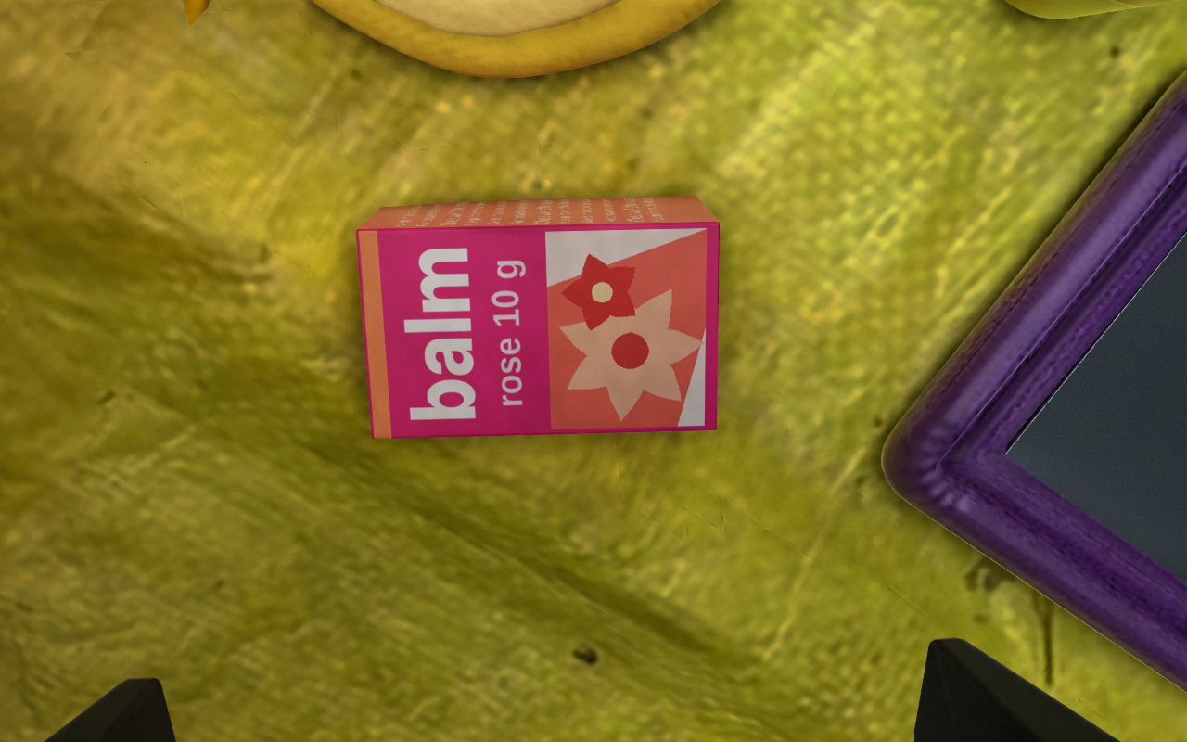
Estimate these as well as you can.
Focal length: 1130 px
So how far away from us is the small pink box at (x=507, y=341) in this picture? 17.0 cm
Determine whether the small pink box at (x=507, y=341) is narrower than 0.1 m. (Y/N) Y
